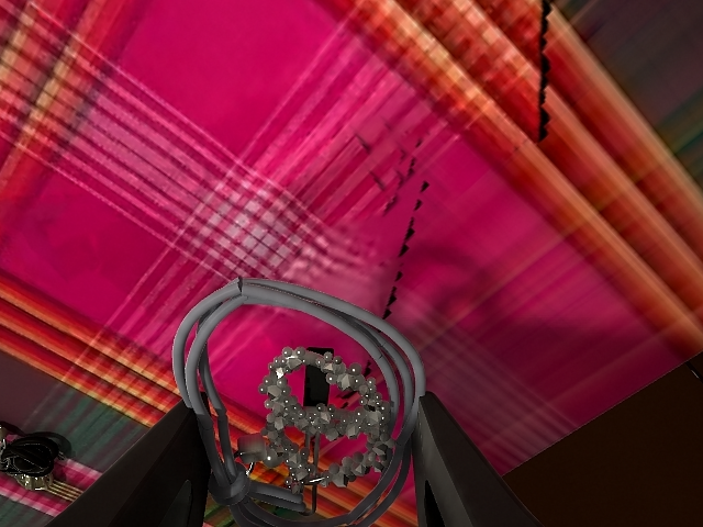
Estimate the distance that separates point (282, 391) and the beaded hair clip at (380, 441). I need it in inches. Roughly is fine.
1 inch
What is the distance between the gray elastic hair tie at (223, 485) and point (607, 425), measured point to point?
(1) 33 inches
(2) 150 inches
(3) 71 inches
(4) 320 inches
1
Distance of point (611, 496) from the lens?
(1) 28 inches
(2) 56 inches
1
